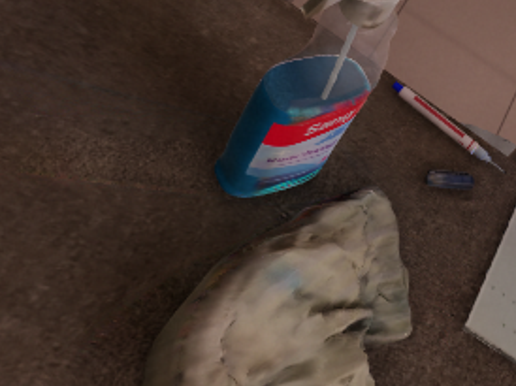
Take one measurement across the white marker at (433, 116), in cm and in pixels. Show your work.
True span ~ 12.5 cm
Opposite edges: (393, 84), (505, 173)
Span in pixels = sqrt((505 - 393)**2 + (173 - 84)**2) = 143 px
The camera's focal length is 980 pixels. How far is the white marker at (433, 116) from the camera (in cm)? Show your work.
Distance = focal length * true span / span in pixels = 980 * 12.5 / 143 = 85.7 cm
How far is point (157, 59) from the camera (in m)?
0.782
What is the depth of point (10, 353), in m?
0.611
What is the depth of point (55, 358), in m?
0.620
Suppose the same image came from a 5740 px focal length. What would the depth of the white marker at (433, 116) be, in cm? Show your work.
Distance = focal length * true span / span in pixels = 5740 * 12.5 / 143 = 501.7 cm
